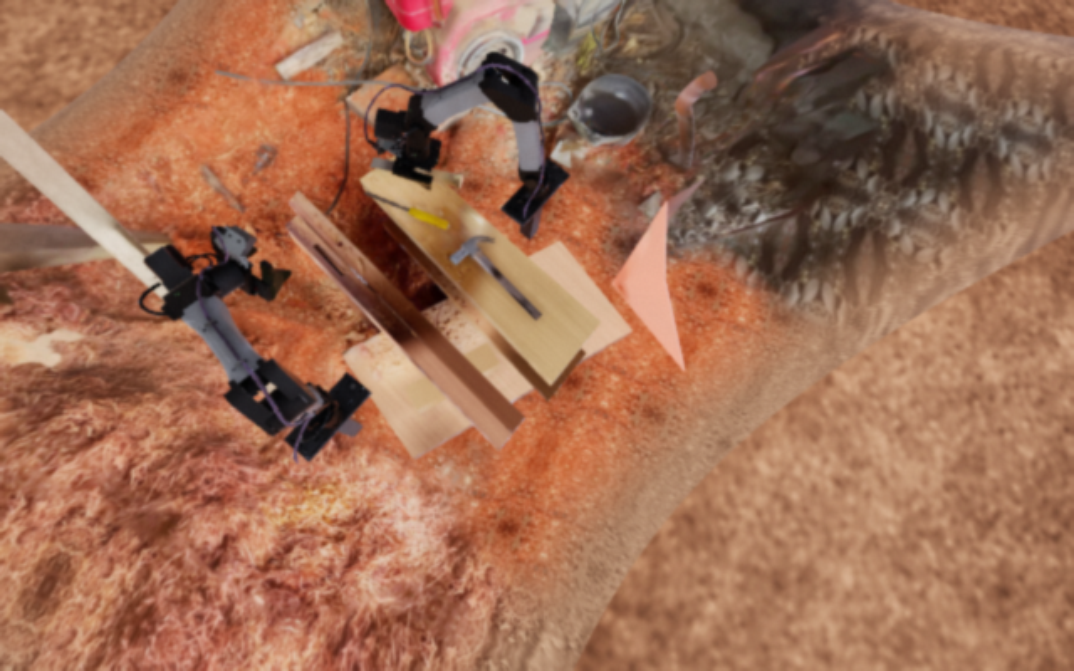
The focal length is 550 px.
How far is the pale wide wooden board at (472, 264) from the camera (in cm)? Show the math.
Real size ≈ 19.0 cm
Opposite edges: (454, 283), (503, 234)
Size in the image = √((503 − 454)² + (283 − 234)²) = 69 px
Depth = focal length × real size / size in the image = 550 × 19.0 / 69 = 151.4 cm
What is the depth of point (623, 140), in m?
1.79
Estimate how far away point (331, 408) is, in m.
1.22
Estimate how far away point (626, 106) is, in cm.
188.7
